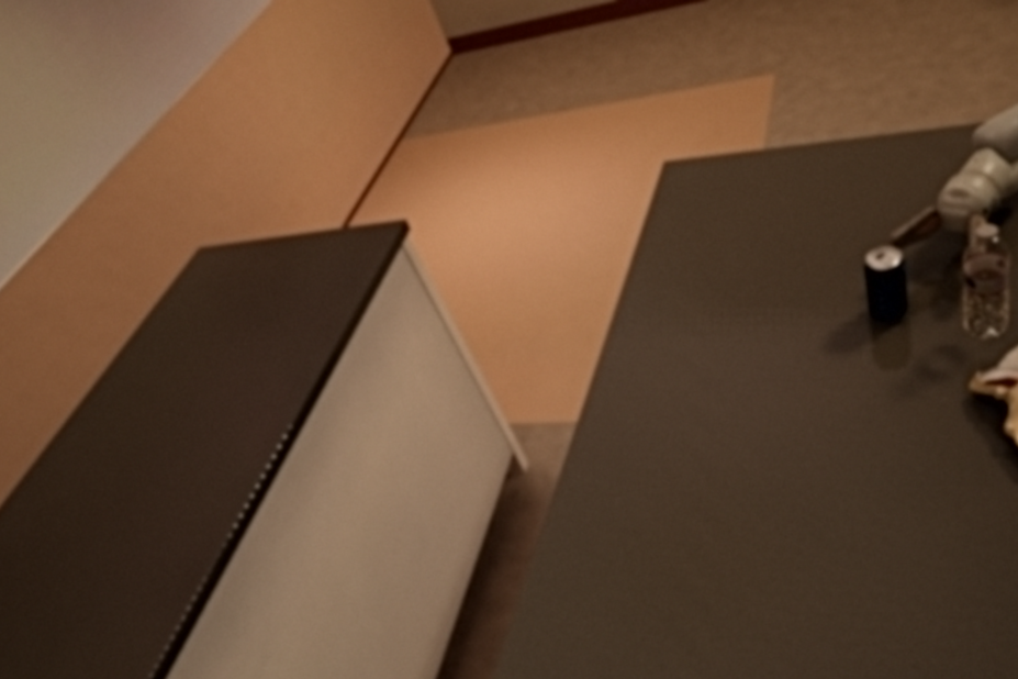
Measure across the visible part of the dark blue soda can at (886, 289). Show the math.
Actual span ≈ 12.8 cm
Endpoints: (882, 247), (889, 321)
Apparent span = √((889 - 882)² + (321 - 247)²) = 74 px
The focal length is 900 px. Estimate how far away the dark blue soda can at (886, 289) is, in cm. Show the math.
Depth = focal length × actual span / apparent span = 900 × 12.8 / 74 = 155.7 cm
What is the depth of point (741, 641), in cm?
123.7
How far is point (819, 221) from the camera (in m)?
1.800
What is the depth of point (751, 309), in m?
1.688
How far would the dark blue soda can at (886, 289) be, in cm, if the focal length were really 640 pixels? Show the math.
Depth = focal length × actual span / apparent span = 640 × 12.8 / 74 = 110.7 cm
